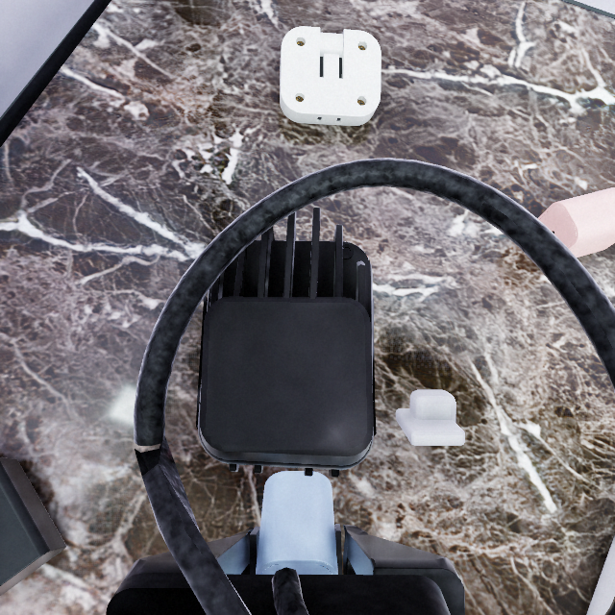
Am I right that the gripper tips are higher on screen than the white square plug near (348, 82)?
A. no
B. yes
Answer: A
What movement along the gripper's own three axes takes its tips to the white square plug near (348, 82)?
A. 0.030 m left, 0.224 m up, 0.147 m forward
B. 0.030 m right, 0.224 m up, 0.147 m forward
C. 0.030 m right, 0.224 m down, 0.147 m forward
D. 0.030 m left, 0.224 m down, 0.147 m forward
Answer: B
